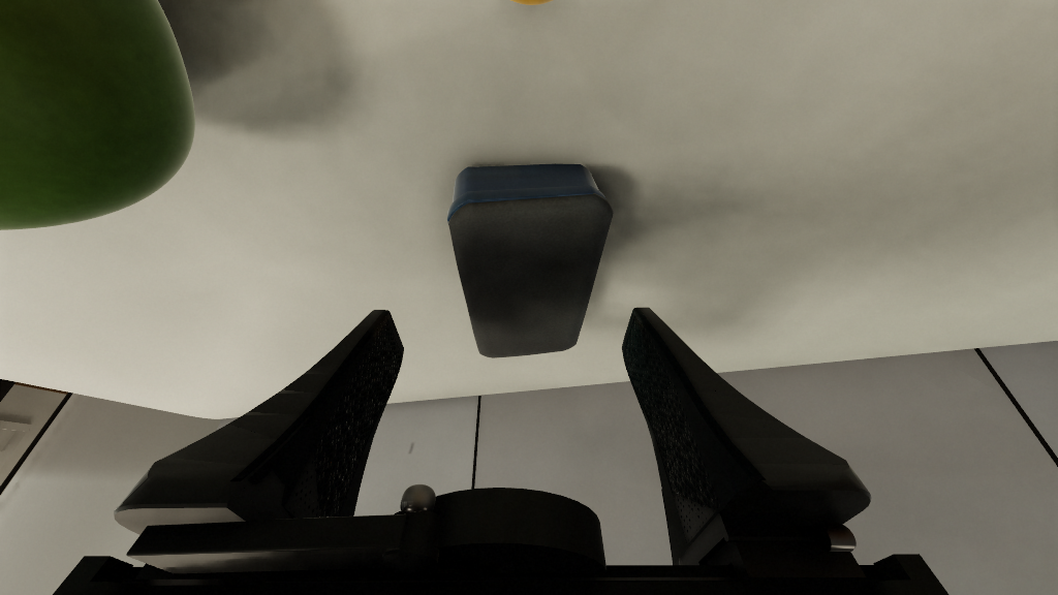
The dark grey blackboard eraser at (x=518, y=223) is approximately 5.3 cm in width.
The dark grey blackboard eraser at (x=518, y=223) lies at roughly 11.1 cm from the camera.
